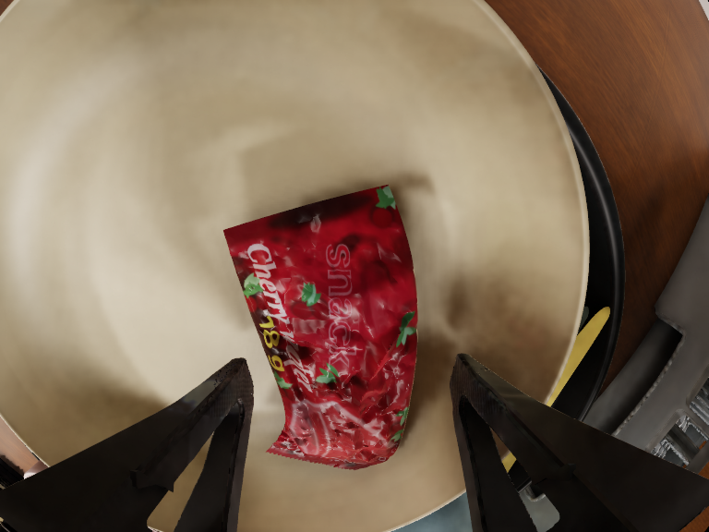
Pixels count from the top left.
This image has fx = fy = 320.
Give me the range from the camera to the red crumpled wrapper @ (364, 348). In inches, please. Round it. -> Roughly 3 inches.
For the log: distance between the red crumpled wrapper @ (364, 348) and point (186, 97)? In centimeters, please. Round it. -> Roughly 9 centimeters.
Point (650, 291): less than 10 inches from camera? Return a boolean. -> True
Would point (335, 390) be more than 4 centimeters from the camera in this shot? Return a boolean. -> True
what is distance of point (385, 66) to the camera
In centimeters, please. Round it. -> Roughly 7 centimeters.
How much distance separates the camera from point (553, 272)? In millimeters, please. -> Roughly 68 millimeters.
